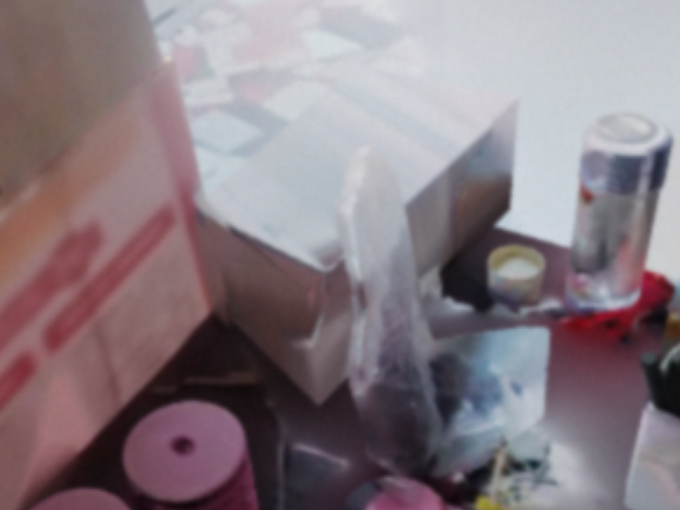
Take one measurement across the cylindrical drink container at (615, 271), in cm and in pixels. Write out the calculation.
Actual span ≈ 6.9 cm
Edges: (571, 250), (647, 260)
Span in the image = √((647 - 571)² + (260 - 250)²) = 77 px
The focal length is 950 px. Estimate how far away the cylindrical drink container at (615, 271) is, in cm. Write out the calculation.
Depth = focal length · actual span / span in the image = 950 · 6.9 / 77 = 85.1 cm
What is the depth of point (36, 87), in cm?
70.5
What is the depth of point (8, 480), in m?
0.799
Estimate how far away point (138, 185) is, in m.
0.825
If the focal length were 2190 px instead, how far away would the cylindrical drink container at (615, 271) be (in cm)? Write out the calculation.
Depth = focal length · actual span / span in the image = 2190 · 6.9 / 77 = 196.2 cm
